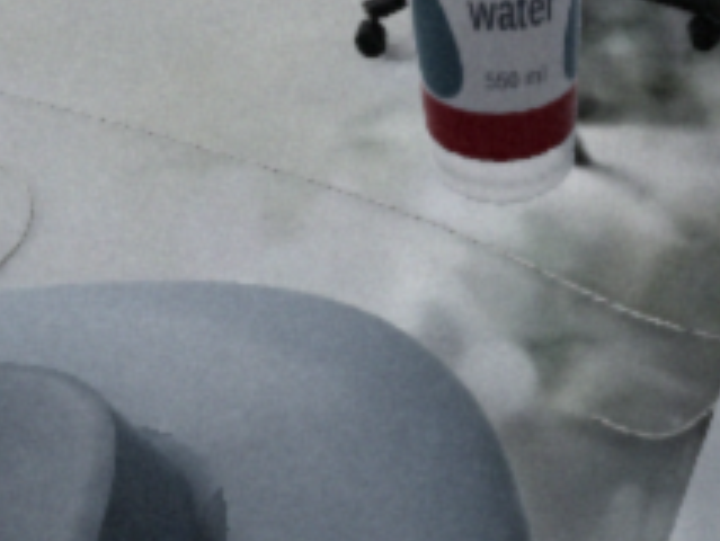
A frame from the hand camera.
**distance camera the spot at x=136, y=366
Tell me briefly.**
The distance from the camera to the spot at x=136, y=366 is 0.403 meters.

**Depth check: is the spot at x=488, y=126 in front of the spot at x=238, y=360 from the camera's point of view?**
yes

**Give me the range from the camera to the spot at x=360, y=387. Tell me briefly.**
The spot at x=360, y=387 is at a depth of 0.367 meters.

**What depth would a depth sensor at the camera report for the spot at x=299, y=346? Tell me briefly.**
The distance between the lens and the spot at x=299, y=346 is 0.396 meters.

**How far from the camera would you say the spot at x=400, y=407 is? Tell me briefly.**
The estimated depth of the spot at x=400, y=407 from the camera is 0.353 meters.

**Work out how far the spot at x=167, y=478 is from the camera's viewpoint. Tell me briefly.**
The spot at x=167, y=478 sits 0.305 meters from the camera.

